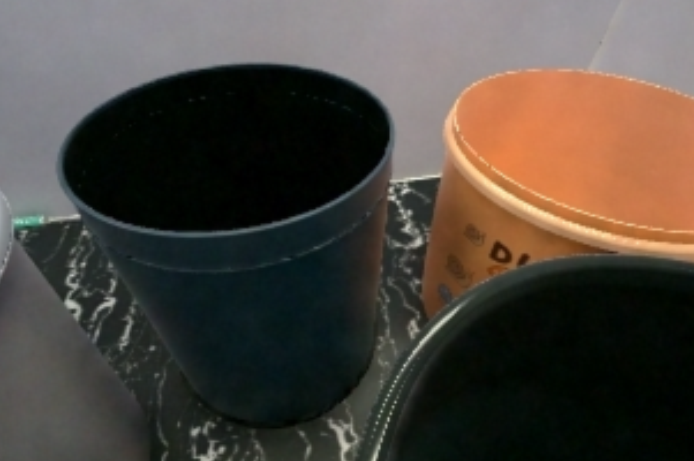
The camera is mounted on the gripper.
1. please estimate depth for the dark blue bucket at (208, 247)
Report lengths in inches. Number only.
7.4
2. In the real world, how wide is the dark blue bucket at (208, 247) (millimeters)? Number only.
216
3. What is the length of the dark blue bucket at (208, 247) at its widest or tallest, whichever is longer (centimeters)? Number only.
33.3
